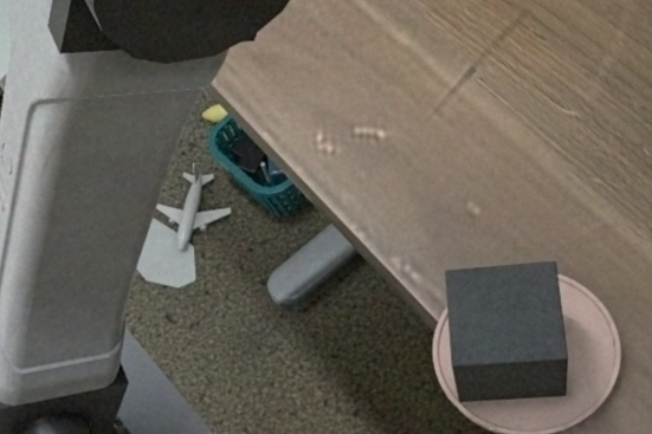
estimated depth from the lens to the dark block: 20.5 inches
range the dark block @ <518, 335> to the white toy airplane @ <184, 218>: 46.2 inches
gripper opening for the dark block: 2.1 inches
